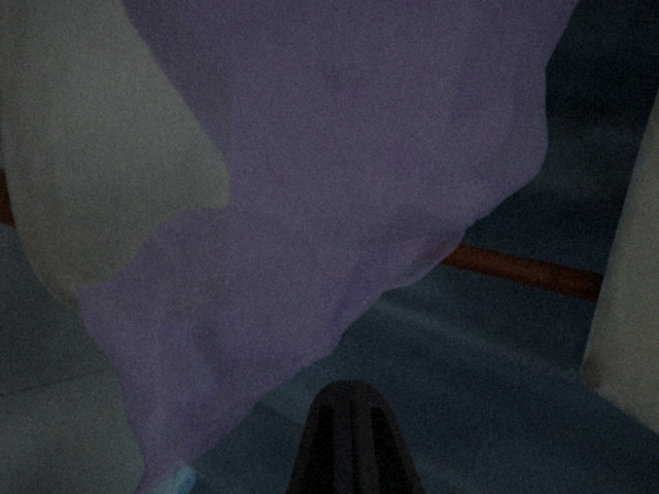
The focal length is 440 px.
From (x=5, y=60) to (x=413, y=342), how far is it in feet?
1.81

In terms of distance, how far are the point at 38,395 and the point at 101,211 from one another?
0.61 meters

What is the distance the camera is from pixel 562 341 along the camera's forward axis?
50.6cm

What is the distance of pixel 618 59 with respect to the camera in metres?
0.48

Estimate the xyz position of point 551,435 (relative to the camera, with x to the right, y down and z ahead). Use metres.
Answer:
(0.273, 0.233, 0.538)

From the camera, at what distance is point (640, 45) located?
18.08 inches

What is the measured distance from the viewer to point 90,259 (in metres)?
0.15

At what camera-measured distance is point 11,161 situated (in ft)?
0.46

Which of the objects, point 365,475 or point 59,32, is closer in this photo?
point 365,475

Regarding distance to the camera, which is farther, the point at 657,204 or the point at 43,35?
the point at 657,204

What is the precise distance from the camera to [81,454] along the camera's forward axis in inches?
27.61

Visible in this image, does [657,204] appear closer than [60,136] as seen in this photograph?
No

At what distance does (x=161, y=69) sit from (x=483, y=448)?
582 mm

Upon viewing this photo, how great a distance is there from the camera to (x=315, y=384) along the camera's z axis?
0.68 metres

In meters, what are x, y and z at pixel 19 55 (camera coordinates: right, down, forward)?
(-0.094, -0.058, 0.133)

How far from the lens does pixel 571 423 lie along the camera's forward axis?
52.7 centimetres

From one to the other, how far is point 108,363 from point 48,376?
3.56 inches
